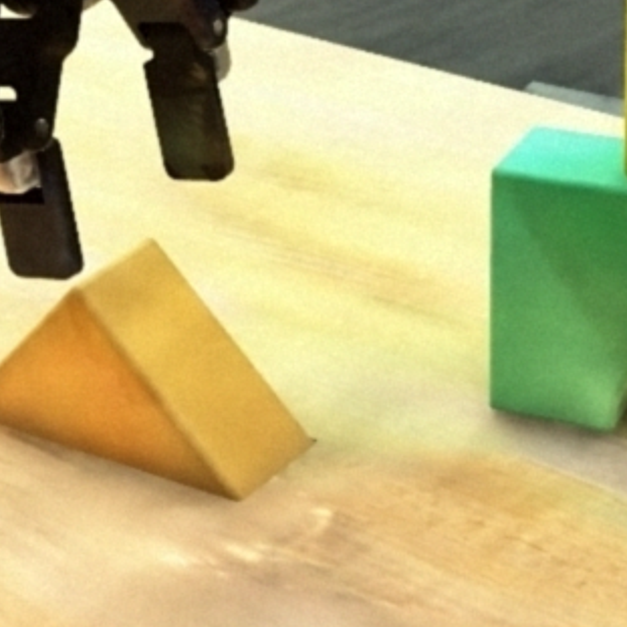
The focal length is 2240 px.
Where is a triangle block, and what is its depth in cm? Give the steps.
Position in the image: (178, 367)
Edge pixels: (46, 313), (184, 485)
Apparent span = √((184 - 46)² + (485 - 313)²) = 221 px
True span ≈ 6.0 cm
Distance from the camera = focal length · true span / apparent span = 2240 · 6.0 / 221 = 60.8 cm
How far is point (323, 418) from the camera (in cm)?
64.1
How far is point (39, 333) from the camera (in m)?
0.62
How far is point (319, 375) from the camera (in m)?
0.67
